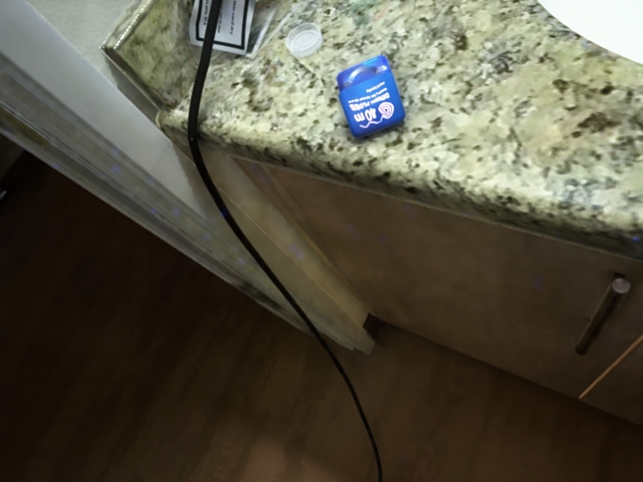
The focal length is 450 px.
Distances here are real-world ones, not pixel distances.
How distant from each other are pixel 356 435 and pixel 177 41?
35.94 inches

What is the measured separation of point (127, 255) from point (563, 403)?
1329 millimetres

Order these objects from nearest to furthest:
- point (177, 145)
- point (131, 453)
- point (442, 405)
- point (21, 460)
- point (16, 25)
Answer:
point (16, 25) < point (177, 145) < point (442, 405) < point (131, 453) < point (21, 460)

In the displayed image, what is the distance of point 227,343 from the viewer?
49.49 inches

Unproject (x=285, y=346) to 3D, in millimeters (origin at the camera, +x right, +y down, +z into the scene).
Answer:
(-96, 276, 1193)

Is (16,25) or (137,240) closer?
(16,25)

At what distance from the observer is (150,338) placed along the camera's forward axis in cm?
135.6

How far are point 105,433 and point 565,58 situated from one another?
4.602 ft

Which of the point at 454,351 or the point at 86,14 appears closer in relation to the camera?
the point at 86,14

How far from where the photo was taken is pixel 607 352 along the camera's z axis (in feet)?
1.74

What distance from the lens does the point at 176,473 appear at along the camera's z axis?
1.15 meters

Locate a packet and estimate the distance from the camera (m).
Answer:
(223,28), 0.403 m

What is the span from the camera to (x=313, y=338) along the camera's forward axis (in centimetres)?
117.4

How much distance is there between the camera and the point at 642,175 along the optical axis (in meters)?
0.25

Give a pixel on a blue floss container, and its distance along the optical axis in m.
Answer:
[367,104], 0.313 m

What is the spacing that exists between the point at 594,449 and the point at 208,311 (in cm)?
98.7

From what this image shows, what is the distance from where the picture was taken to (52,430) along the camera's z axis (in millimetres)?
1339

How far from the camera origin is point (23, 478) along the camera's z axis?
130.3 centimetres

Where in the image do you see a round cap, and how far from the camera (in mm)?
[311,39], 392 mm

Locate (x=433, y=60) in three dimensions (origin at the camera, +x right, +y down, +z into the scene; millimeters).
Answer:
(83, -134, 336)
